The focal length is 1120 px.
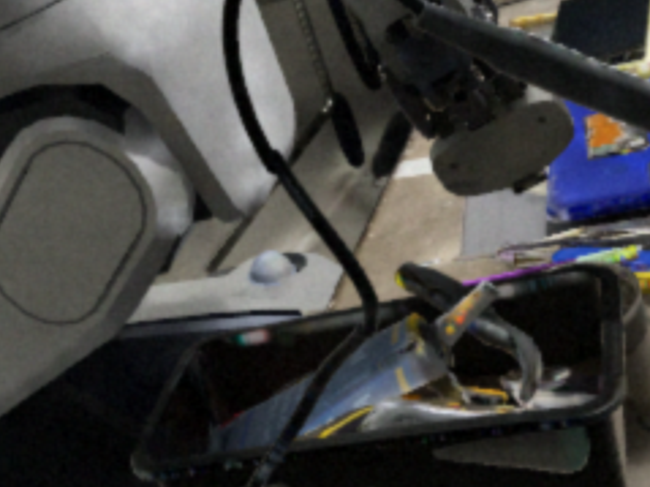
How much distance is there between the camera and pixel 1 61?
0.67m

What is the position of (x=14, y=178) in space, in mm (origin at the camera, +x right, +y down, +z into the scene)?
(-209, -44, 732)

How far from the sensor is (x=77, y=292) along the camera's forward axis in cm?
76.9

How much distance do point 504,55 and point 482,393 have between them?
6.38 inches

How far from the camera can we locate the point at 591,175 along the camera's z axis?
625 millimetres

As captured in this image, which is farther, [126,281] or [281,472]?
[126,281]

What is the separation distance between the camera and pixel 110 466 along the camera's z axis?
39.94 inches

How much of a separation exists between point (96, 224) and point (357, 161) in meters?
1.47

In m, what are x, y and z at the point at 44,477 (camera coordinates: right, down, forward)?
(-0.248, 0.207, 0.975)

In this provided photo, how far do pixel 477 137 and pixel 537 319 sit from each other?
86mm

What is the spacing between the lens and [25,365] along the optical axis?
0.82m

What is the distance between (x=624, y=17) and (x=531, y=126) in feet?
1.22

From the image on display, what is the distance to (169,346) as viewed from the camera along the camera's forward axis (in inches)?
42.79

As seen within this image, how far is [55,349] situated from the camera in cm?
80.7

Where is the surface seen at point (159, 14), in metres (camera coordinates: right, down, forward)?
(-0.103, -0.142, 0.679)

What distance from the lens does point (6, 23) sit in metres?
0.66

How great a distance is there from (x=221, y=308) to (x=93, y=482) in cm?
20.4

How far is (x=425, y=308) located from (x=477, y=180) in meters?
0.06

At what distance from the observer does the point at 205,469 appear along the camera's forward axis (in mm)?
436
